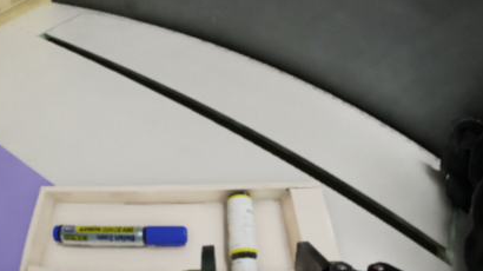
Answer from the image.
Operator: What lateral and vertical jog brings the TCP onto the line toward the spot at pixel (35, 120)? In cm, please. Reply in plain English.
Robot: You'd go 28 cm left and 10 cm up.
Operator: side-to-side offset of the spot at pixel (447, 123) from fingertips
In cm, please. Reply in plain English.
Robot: 32 cm right to line up with the spot at pixel (447, 123).
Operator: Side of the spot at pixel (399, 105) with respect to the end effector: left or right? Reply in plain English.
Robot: Looks like right.
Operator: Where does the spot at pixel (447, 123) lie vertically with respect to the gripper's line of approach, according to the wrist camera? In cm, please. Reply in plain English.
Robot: Target offset 10 cm up.
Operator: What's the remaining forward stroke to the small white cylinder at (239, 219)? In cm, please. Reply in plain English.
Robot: 8 cm or so.
